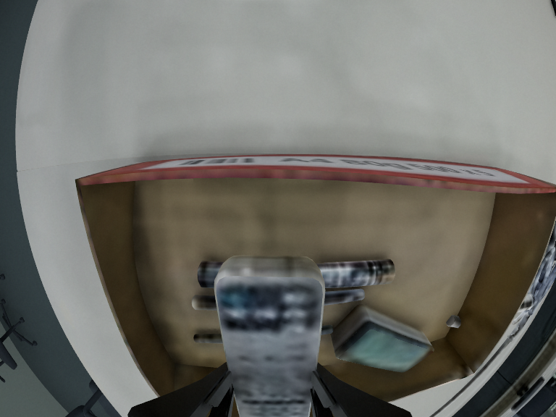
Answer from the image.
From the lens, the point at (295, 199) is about 16.6 cm away.
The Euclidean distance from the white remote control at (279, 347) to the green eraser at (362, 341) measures 10.4 cm.
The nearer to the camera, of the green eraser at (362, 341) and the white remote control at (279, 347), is the white remote control.
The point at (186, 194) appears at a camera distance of 16.3 cm.
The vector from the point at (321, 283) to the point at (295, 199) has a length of 8.1 cm.
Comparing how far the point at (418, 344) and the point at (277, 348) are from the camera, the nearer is the point at (277, 348).
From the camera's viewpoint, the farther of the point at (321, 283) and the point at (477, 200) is the point at (477, 200).
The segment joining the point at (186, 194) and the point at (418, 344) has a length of 24.2 cm.
